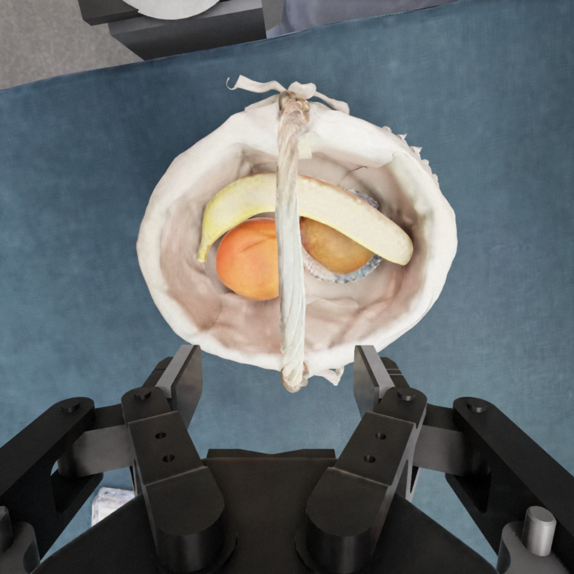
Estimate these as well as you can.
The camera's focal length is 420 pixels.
Query: Who's farther from the camera here, the yellow banana @ (378,228) or pixel (531,231)?
Result: pixel (531,231)
Query: Say the depth of pixel (176,564).
Result: 6.9 cm
Query: How much distance separates the camera from pixel (180,519)?
Result: 7.0 cm
Query: does the camera sit more than 18 cm from pixel (461,179)
Write 1 for yes and 0 for no.
Result: 1
Query: Relative to the camera, is pixel (419,183) nearer than pixel (189,286)? Write 1 for yes and 0 for no.
Result: 1
